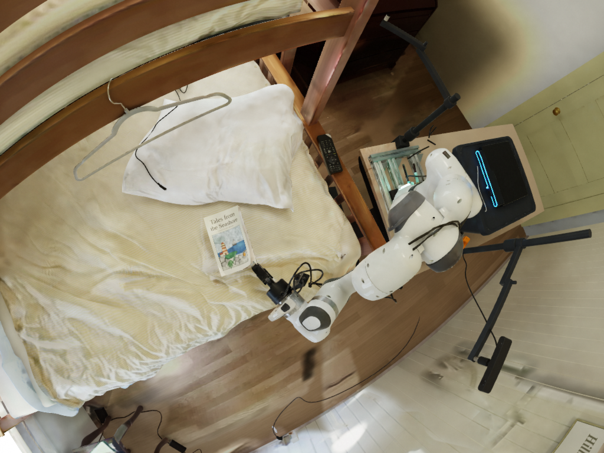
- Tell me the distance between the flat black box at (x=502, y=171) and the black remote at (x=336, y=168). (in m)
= 0.760
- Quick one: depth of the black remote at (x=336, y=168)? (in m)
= 1.061
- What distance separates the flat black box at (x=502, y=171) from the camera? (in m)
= 1.072
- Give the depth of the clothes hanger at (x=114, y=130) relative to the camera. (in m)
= 0.509
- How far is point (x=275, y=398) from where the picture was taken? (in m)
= 1.754
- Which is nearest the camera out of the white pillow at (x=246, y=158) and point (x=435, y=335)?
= white pillow at (x=246, y=158)
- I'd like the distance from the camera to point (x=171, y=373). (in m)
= 1.655
